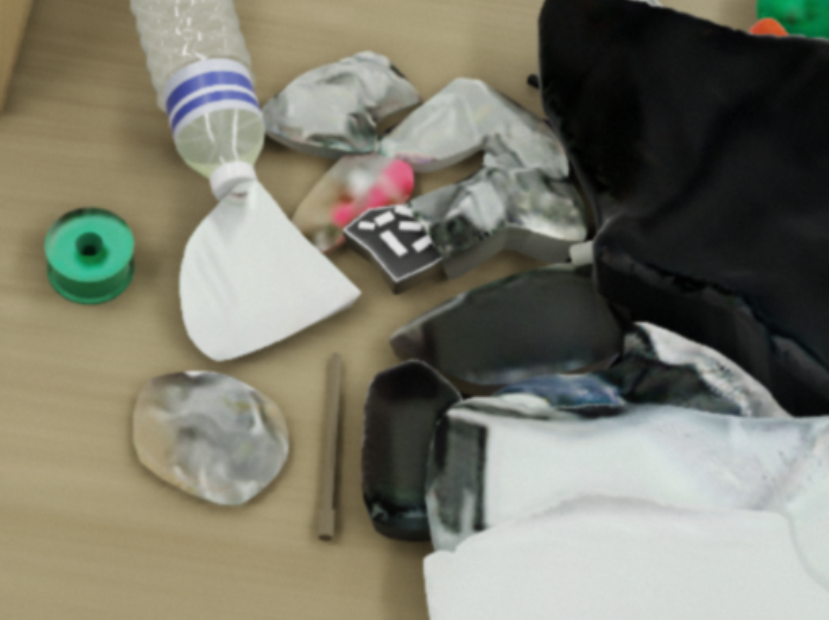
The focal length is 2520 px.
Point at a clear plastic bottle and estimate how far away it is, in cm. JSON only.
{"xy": [210, 106], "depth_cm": 141.1}
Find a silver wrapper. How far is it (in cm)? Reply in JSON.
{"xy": [517, 197], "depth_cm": 141.0}
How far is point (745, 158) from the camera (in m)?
1.377
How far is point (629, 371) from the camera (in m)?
1.355
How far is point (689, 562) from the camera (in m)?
1.272
